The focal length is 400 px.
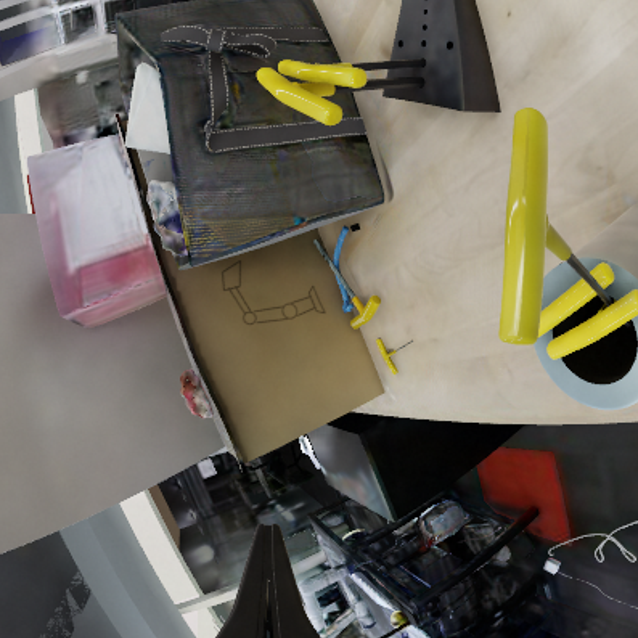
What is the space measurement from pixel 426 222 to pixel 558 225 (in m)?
0.21

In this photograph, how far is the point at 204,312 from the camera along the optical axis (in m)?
0.73

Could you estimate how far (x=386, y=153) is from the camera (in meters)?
0.54

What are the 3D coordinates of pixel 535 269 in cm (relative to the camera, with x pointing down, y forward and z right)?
(-1.2, 10.6, 6.4)

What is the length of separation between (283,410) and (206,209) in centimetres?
44.5

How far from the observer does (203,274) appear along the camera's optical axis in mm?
739

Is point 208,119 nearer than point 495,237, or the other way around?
point 208,119

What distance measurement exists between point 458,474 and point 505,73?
61.04 inches

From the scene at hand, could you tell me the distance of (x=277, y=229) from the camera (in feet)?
1.72

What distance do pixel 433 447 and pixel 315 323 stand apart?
0.98 meters

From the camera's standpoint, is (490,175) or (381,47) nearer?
(490,175)

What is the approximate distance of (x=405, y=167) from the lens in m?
0.52

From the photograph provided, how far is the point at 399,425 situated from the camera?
147.7 cm

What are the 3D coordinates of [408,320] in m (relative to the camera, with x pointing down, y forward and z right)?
(0.005, 0.664, 0.152)

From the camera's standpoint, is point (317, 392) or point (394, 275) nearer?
point (394, 275)

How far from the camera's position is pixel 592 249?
0.20 m

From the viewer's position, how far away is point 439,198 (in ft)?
1.59
